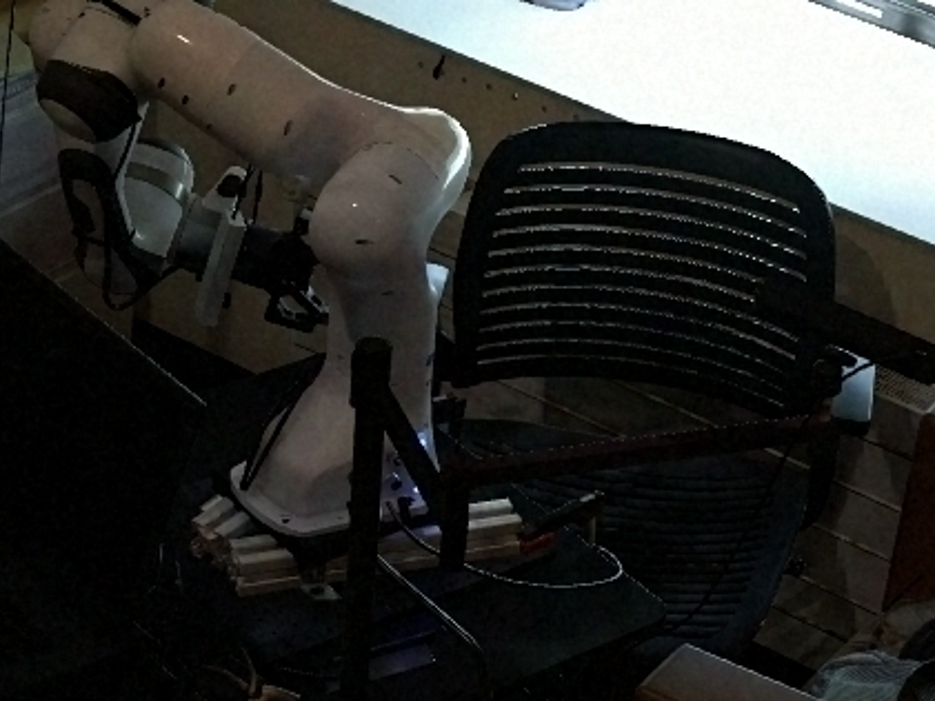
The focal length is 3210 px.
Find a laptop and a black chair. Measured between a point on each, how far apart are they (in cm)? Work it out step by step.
Laptop: pixel (23, 586), depth ≈ 305.6 cm
Black chair: pixel (638, 149), depth ≈ 393.4 cm
Offset in the image plane ≈ 78.9 cm
Depth offset = 393.4 − 305.6 = 87.8 cm
Total distance = √(offset in the image plane² + depth offset²) = √(78.9² + 87.8²) = 118.0 cm
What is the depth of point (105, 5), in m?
3.228
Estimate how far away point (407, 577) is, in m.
3.331
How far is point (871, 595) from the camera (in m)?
4.119
